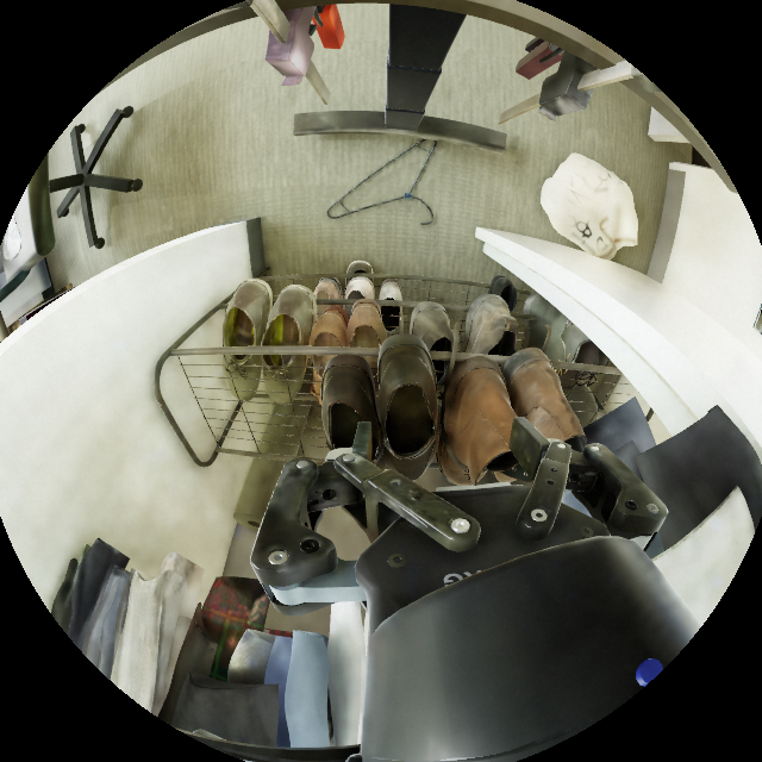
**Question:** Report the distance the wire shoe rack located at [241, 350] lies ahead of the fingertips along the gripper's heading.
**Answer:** around 0.240 meters

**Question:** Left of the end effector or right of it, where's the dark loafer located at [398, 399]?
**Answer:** left

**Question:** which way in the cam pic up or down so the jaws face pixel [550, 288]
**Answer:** up

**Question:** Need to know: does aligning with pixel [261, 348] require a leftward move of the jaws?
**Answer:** yep

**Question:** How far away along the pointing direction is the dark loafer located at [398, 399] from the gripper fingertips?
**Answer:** around 0.242 meters

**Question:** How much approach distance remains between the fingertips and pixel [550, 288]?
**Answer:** around 0.316 meters

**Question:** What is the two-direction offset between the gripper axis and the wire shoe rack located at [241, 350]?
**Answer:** left by 0.269 meters / up by 0.009 meters

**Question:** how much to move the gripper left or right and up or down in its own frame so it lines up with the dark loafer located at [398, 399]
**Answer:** left by 0.018 meters / down by 0.069 meters

